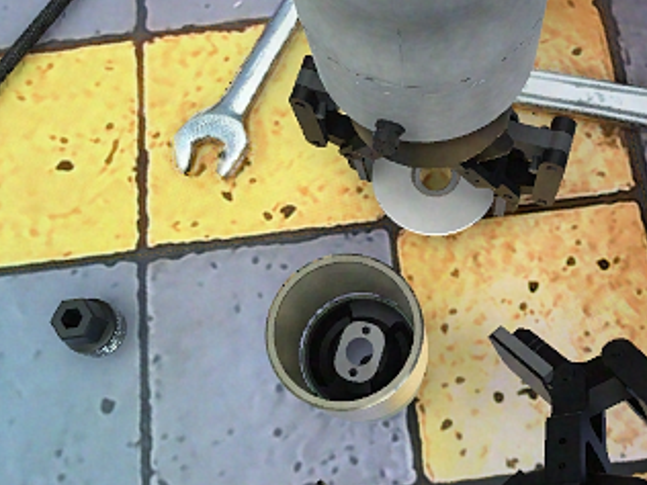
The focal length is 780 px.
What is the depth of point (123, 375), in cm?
45.5
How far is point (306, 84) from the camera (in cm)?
37.3
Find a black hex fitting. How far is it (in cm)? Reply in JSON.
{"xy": [89, 322], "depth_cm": 42.7}
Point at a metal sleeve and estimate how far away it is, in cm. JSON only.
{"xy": [330, 271], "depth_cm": 35.6}
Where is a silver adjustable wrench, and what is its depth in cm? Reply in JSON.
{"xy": [625, 103], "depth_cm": 48.0}
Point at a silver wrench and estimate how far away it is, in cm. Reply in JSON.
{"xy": [238, 97], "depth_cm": 49.6}
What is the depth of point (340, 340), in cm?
39.4
